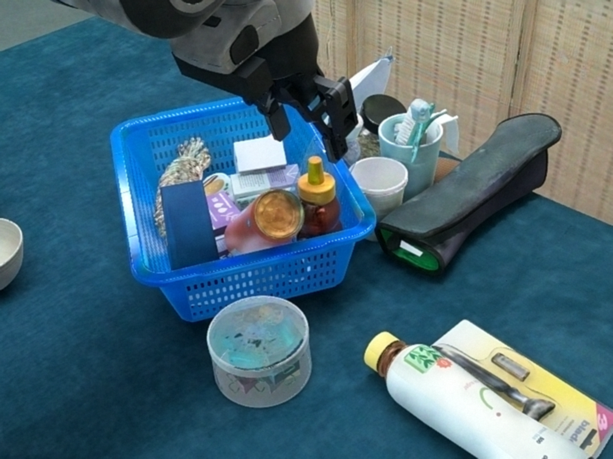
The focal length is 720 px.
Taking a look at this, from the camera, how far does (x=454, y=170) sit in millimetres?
923

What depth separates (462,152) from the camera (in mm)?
1833

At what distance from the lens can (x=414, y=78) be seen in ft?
6.05

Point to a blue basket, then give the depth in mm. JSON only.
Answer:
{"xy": [133, 204], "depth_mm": 835}

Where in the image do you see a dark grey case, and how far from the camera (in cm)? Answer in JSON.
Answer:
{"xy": [435, 214], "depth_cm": 85.0}

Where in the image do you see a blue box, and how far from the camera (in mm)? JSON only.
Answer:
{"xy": [187, 249], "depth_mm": 789}

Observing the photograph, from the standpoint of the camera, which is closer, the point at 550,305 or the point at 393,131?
the point at 550,305

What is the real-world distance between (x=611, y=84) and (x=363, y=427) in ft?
3.27

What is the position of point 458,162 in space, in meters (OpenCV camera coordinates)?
(0.218, -0.097, 1.037)

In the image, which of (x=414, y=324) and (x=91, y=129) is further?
(x=91, y=129)

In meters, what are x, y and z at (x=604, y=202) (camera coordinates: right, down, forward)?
(0.626, -0.058, 1.520)

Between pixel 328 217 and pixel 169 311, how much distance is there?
21.9 centimetres

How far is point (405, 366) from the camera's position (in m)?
0.69

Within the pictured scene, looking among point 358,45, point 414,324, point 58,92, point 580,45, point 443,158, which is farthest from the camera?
point 358,45

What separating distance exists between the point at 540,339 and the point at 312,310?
252 millimetres

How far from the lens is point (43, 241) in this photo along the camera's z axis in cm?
96.2

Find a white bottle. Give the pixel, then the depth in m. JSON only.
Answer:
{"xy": [433, 384], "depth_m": 0.666}

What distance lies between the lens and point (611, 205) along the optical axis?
1.51 metres

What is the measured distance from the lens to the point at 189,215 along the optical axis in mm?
836

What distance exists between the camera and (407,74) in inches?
73.15

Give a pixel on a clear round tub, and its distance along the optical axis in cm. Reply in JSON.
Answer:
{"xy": [246, 391], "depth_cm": 71.3}

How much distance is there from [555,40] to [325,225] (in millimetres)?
913
